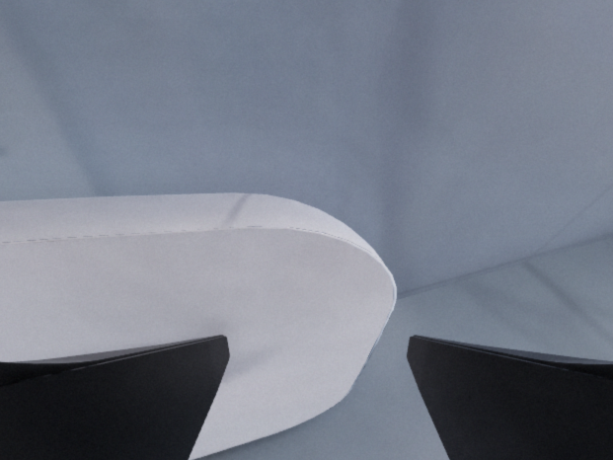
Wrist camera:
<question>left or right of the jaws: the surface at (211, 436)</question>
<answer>left</answer>
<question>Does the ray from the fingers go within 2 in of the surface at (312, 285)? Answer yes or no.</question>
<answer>yes</answer>
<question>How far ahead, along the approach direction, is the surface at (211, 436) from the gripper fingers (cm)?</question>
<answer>4.5</answer>
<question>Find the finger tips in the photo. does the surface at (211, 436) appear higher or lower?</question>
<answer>lower</answer>
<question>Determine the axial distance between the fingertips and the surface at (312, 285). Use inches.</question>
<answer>0.3</answer>
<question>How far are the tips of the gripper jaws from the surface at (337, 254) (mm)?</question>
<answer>40</answer>
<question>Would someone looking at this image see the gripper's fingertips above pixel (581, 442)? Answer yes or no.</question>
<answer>yes</answer>
